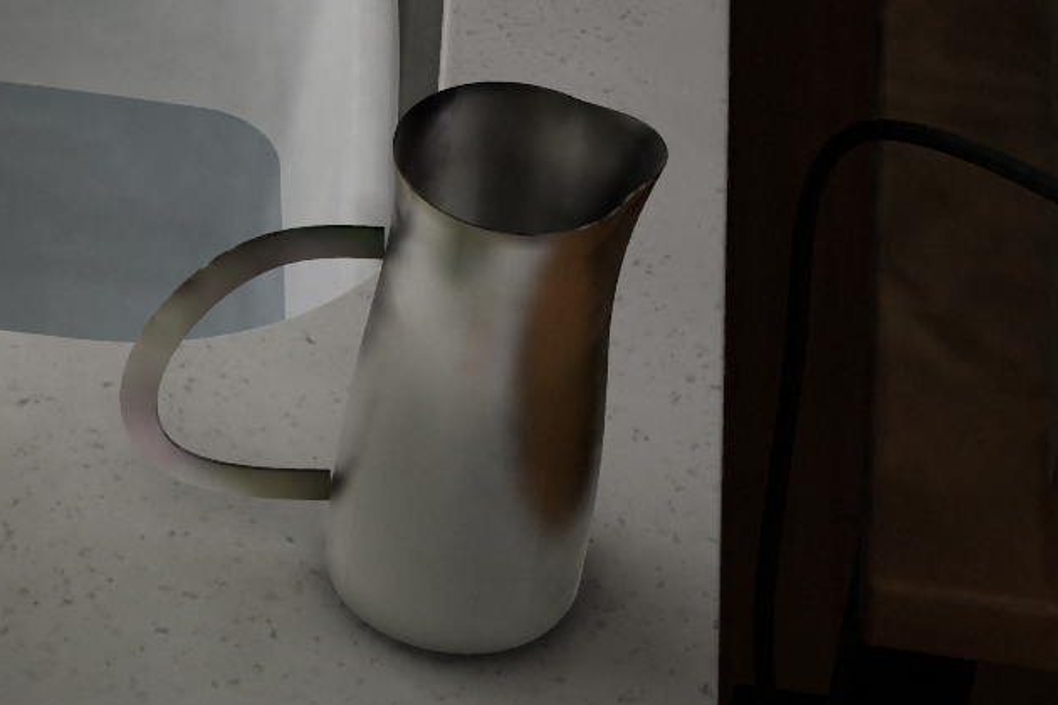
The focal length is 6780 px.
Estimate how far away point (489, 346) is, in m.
2.018
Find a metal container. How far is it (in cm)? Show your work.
Position in the image: (462, 450)
Opposite edges: (164, 301), (606, 393)
Span in the image = sqrt((606 - 164)**2 + (393 - 301)**2) = 451 px
Actual span ~ 13.8 cm
Depth = focal length * actual span / span in the image = 6780 * 13.8 / 451 = 207.5 cm
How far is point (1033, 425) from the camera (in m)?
2.476
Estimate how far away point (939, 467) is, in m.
2.452
